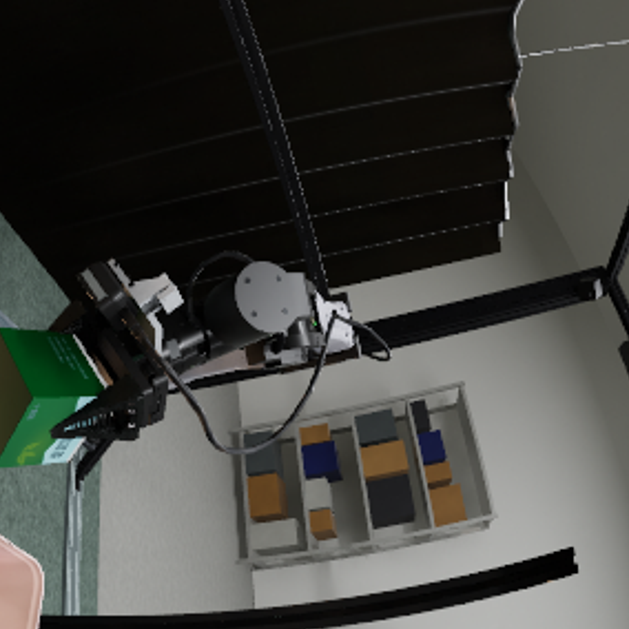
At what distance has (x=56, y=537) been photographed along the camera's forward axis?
162.1 cm

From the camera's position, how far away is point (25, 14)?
3.689ft

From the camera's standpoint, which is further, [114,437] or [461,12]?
[461,12]

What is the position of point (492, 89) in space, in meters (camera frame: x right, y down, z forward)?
(0.570, -0.673, 1.579)

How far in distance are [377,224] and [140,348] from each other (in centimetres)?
164.5

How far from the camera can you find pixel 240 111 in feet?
4.926

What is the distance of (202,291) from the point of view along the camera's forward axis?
85.69 inches

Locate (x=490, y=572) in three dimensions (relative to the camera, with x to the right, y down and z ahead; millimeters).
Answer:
(258, 354, 706)

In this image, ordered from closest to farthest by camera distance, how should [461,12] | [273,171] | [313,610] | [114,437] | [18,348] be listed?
[18,348] < [114,437] < [313,610] < [461,12] < [273,171]

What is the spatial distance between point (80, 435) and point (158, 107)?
130.5 cm

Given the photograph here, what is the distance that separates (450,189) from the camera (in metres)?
1.857

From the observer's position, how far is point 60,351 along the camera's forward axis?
402mm

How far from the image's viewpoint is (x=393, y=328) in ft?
6.261

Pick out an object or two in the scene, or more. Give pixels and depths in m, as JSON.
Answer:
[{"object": "green square box", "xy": [27, 382], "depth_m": 0.347}]

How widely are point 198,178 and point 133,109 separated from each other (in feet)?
1.013

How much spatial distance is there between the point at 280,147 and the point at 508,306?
3.508ft

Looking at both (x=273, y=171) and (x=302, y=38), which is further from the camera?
(x=273, y=171)

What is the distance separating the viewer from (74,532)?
1.707m
